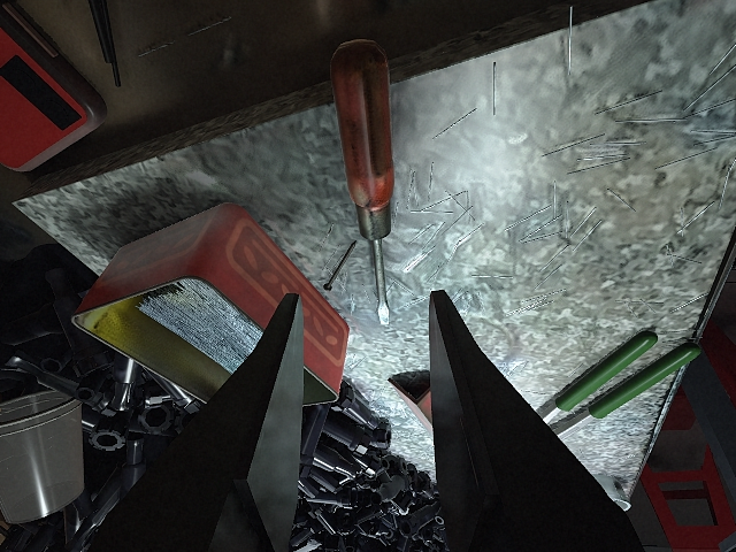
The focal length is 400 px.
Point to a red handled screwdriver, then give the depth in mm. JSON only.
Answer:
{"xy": [375, 167], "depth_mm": 158}

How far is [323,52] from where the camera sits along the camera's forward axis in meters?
0.171

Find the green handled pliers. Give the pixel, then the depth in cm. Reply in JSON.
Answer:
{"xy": [673, 359], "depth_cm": 25.7}

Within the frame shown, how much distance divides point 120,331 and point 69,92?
0.406 ft

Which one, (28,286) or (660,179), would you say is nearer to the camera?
(660,179)

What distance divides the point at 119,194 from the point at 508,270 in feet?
0.692

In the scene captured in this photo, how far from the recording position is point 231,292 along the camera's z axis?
0.182 meters

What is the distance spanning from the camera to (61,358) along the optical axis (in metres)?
0.263

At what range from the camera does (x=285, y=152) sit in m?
0.180

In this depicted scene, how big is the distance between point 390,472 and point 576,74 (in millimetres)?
420

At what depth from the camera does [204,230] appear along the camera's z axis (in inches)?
7.48

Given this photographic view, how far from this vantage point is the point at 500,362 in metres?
0.293

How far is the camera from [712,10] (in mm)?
127

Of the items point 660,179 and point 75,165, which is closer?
point 660,179

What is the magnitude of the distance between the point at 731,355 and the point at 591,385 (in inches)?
55.16

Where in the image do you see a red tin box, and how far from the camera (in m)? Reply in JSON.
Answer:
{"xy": [229, 258], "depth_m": 0.185}

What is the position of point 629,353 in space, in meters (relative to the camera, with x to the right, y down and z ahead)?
(0.166, 0.049, 0.254)

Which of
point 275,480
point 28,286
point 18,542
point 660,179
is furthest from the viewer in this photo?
point 18,542

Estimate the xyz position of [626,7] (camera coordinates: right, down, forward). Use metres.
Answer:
(0.083, -0.086, 0.129)

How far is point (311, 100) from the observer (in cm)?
16.9
